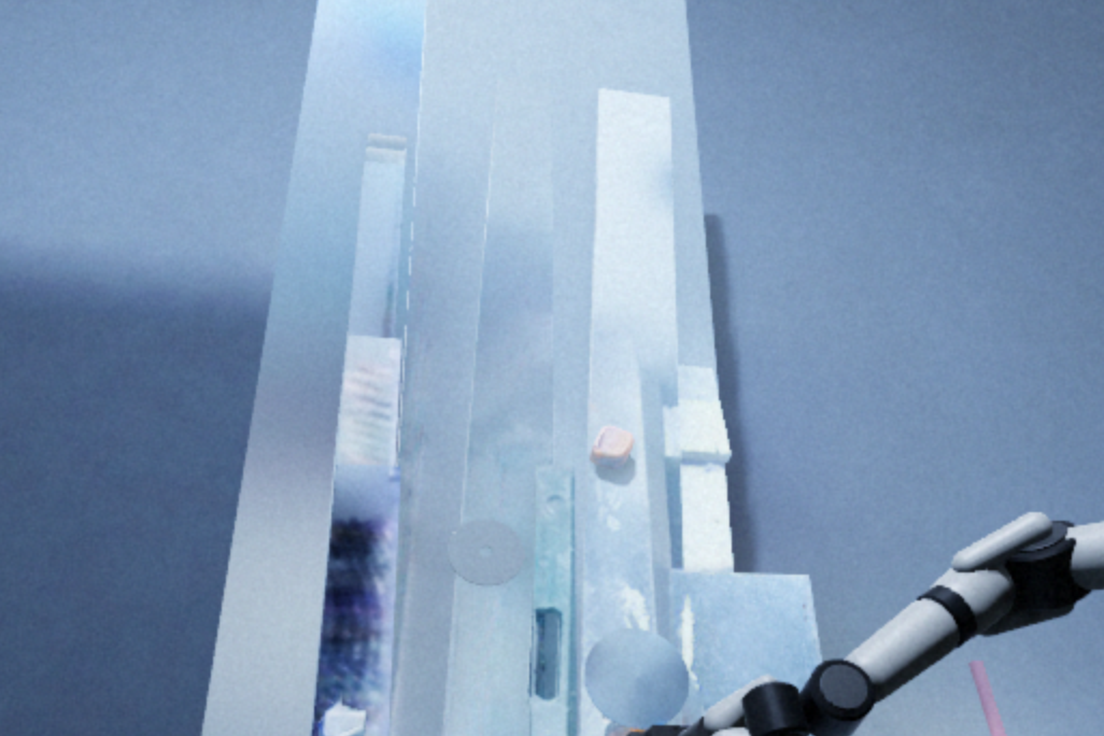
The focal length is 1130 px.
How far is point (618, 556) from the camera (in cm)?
144.1
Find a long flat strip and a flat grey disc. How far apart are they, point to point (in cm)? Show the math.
Long flat strip: pixel (366, 541), depth ~ 91.3 cm
Flat grey disc: pixel (474, 569), depth ~ 138.5 cm
Difference across the image ~ 6.9 cm
Depth difference = 138.5 - 91.3 = 47.2 cm
Total distance = sqrt(difference across the image**2 + depth difference**2) = sqrt(6.9**2 + 47.2**2) = 47.7 cm
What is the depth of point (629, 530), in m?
1.47
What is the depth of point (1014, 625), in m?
1.18
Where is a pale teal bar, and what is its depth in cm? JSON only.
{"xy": [549, 734], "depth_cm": 125.9}
